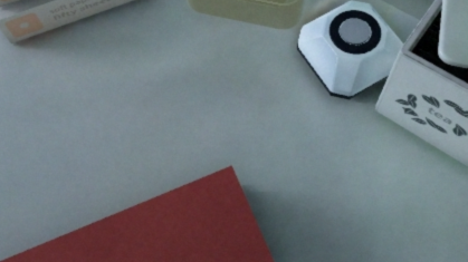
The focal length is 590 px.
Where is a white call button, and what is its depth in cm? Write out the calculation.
Pixel: (340, 61)
Edges: (315, 74), (386, 22)
Span in pixels = sqrt((386 - 315)^2 + (74 - 22)^2) = 88 px
Real span ≈ 5.8 cm
Distance = focal length * real span / span in pixels = 590 * 5.8 / 88 = 38.9 cm
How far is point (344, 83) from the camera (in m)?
0.39
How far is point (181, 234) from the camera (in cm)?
33.0
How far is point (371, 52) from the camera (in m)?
0.38
